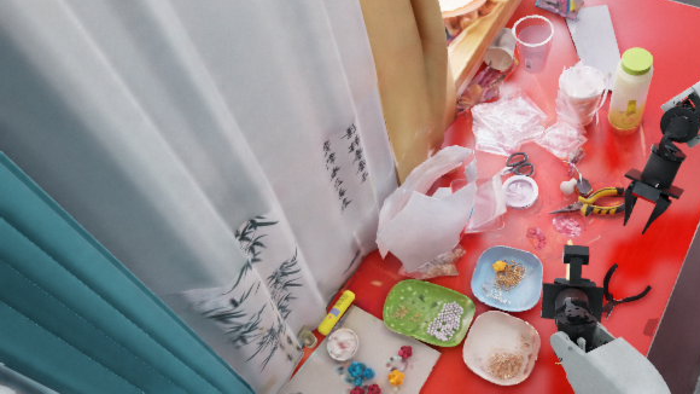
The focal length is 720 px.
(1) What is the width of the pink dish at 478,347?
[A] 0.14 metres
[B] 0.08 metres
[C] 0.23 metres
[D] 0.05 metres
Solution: A
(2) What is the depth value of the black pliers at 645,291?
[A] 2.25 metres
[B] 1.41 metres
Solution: B
